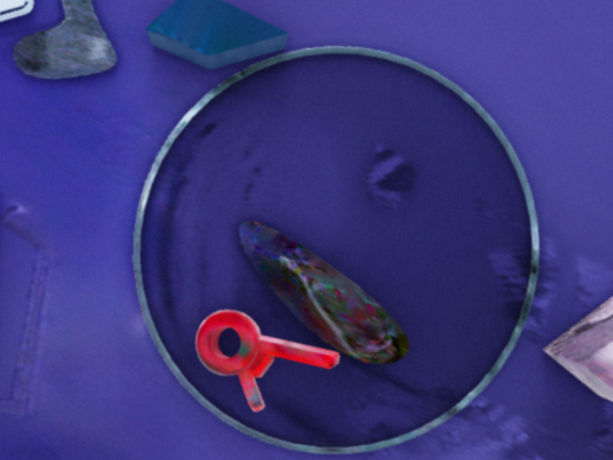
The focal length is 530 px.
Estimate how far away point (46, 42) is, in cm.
48.4
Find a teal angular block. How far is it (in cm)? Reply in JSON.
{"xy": [229, 40], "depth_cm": 45.6}
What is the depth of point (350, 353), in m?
0.485
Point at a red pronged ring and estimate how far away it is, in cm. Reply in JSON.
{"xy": [242, 365], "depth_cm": 46.3}
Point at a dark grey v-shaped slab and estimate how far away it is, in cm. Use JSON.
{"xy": [92, 50], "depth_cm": 48.5}
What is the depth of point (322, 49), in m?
0.478
